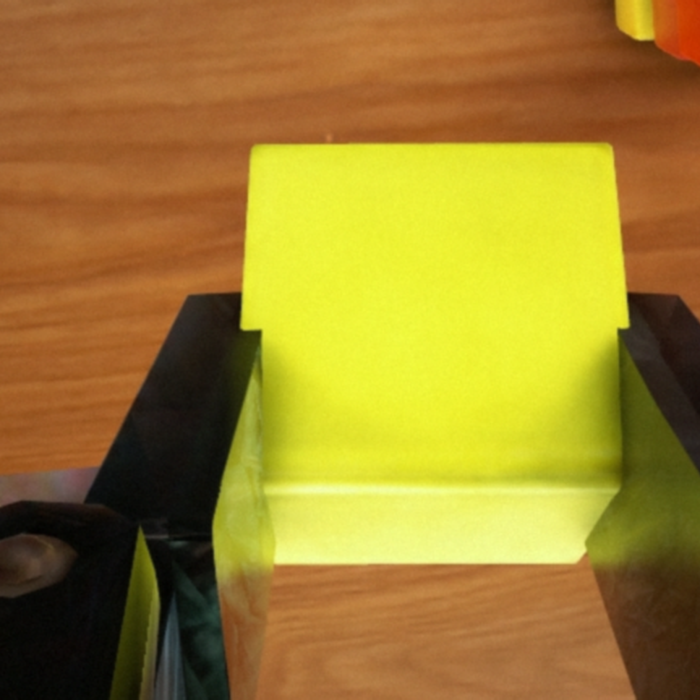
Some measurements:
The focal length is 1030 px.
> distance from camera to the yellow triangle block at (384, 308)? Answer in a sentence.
The picture puts the yellow triangle block at (384, 308) at a depth of 0.077 m.
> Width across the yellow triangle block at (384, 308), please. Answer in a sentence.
Edge to edge, the yellow triangle block at (384, 308) spans 0.026 m.
